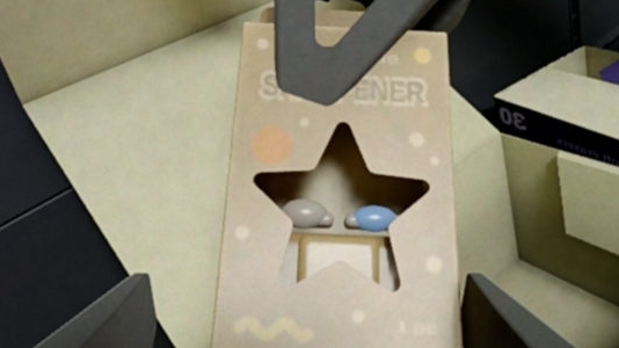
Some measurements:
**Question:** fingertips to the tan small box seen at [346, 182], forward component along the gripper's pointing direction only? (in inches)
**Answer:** about 1.8 inches

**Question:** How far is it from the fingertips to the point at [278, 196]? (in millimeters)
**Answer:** about 43 millimeters

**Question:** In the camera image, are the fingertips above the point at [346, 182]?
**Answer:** no

